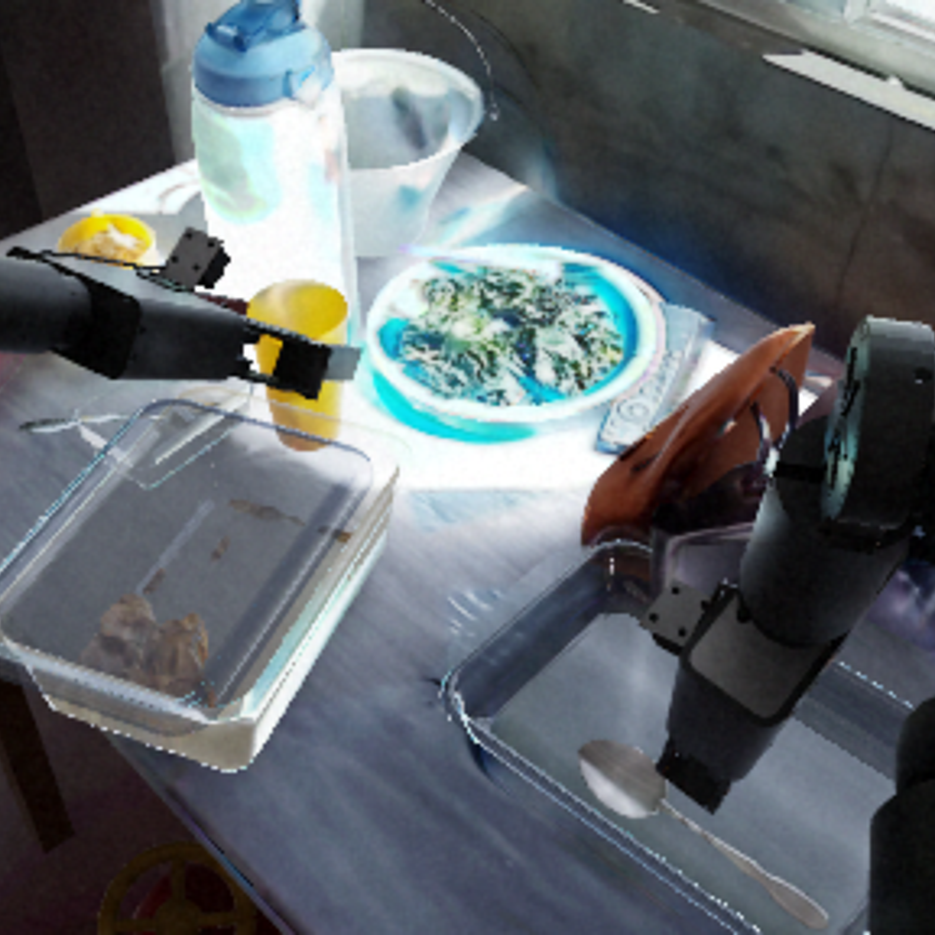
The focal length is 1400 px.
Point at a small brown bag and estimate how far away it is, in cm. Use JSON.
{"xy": [689, 459], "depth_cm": 87.8}
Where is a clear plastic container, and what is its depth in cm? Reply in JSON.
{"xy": [170, 608], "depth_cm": 83.7}
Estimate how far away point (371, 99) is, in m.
1.290
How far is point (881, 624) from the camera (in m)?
0.940
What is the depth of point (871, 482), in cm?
36.7
